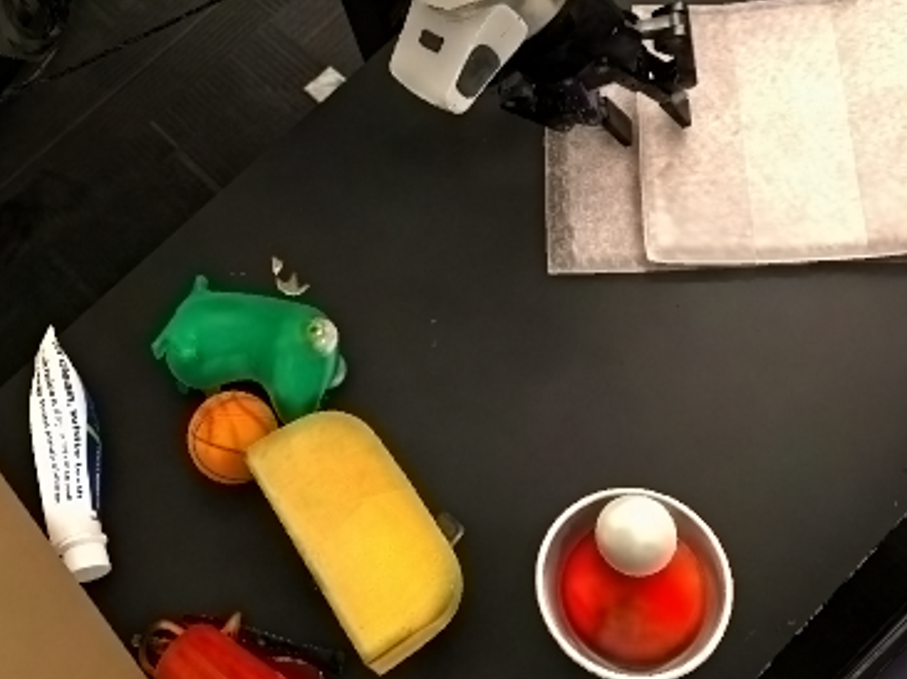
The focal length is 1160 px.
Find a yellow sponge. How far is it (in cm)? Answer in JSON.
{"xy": [318, 464], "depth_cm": 69.9}
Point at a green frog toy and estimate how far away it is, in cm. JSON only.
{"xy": [194, 338], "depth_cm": 78.0}
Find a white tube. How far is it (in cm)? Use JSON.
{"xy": [68, 467], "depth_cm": 79.4}
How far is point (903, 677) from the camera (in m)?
0.547
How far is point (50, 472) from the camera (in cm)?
79.0
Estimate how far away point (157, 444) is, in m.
0.817
